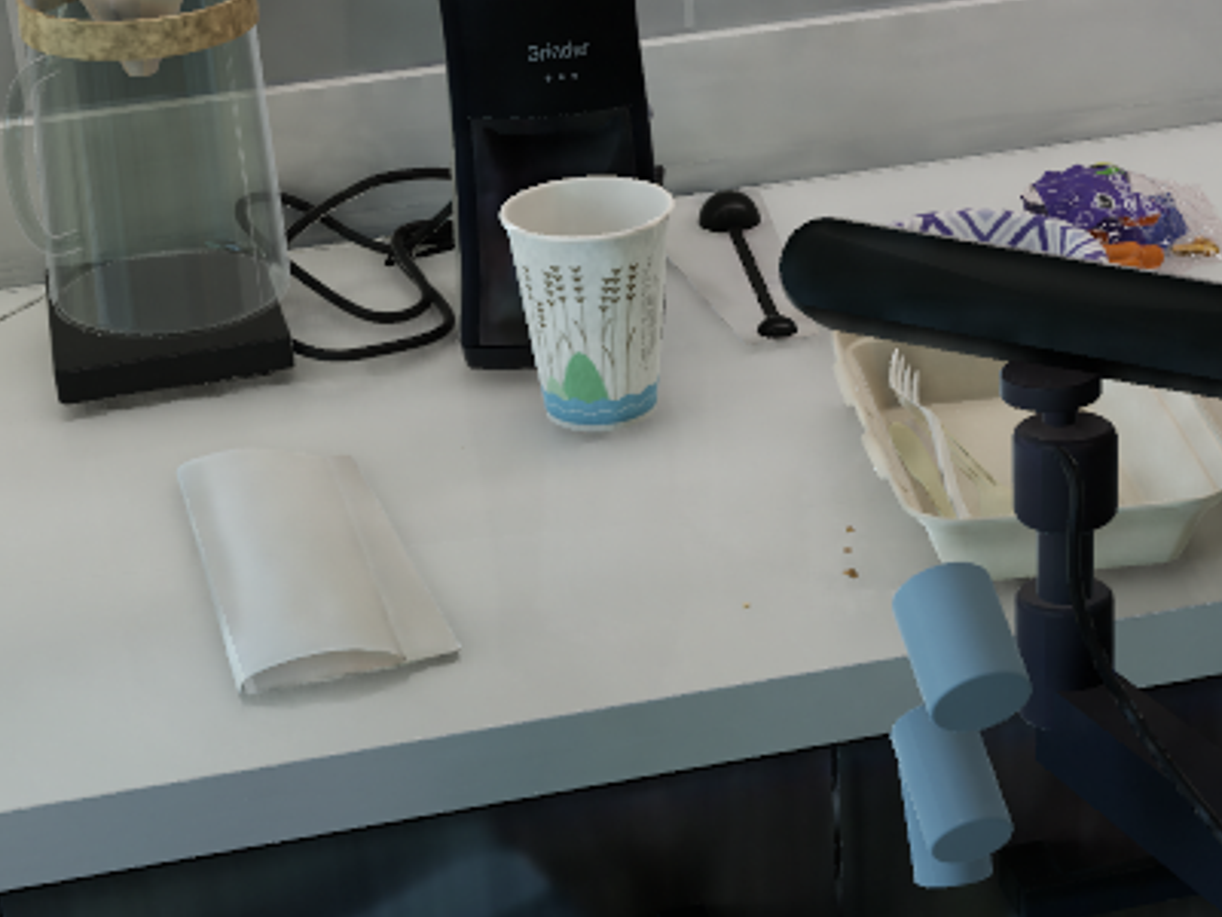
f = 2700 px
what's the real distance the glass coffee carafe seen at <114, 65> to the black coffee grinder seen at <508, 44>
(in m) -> around 0.21 m
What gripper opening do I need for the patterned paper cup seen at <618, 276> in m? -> around 0.07 m
